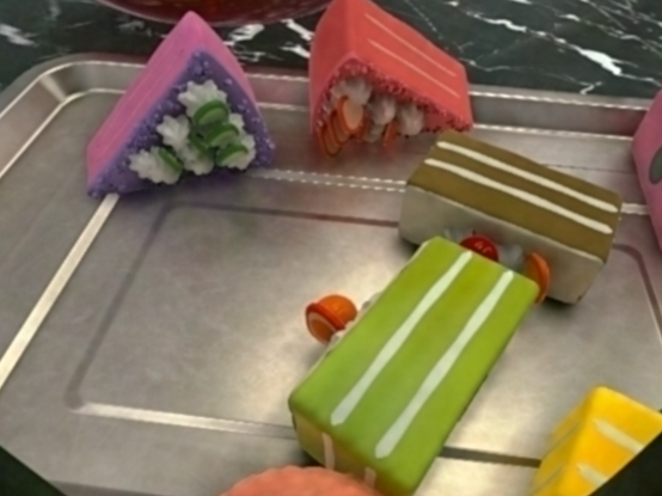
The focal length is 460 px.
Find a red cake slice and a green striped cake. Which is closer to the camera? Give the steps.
Red cake slice: pixel (377, 98), depth ~ 17.7 cm
Green striped cake: pixel (381, 363), depth ~ 10.5 cm
Compare the depths: 10.5 < 17.7
Answer: green striped cake
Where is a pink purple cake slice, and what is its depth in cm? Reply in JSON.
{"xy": [197, 96], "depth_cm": 15.5}
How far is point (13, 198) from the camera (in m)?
0.176
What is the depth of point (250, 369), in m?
0.136
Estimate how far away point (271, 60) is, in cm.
24.7
